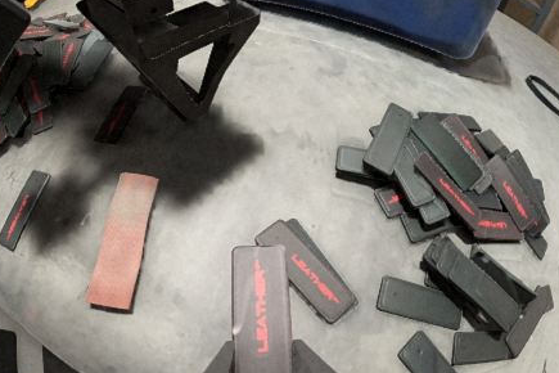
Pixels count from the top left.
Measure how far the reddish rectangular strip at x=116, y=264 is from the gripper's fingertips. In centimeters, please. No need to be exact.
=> approximately 10cm
